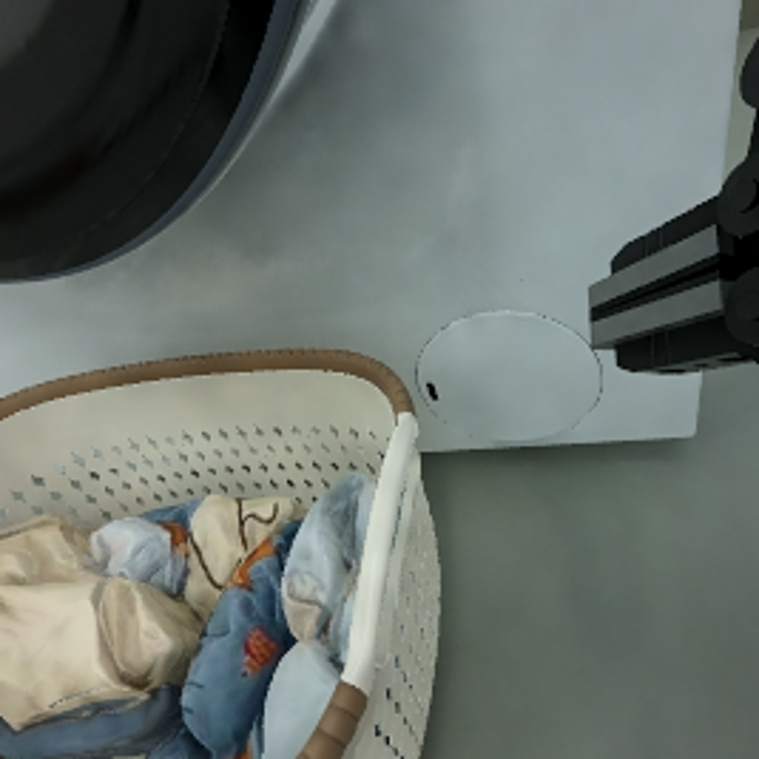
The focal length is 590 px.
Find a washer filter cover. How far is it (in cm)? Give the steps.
Position in the image: (504, 399)
Edge pixels: (418, 375), (601, 375)
Size in the image = 601 - 418 = 183 px
True size ≈ 10.6 cm
Distance from the camera = focal length · true size / size in the image = 590 · 10.6 / 183 = 34.2 cm
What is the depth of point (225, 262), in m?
0.30
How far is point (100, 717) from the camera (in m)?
0.29
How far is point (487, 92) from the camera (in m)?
0.23
